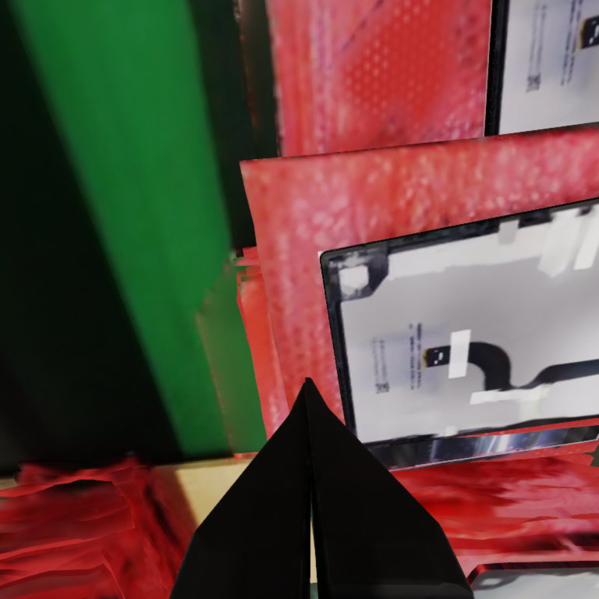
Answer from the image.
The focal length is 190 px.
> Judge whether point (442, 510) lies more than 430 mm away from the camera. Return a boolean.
False
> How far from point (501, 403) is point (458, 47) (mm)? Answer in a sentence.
I get 239 mm.
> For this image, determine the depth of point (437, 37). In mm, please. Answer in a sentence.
It's about 125 mm away.
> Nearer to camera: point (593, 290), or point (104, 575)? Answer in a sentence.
Point (593, 290) is nearer the lens.
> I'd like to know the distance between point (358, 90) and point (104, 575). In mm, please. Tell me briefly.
About 394 mm.
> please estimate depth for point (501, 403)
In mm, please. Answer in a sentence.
The depth is 132 mm.
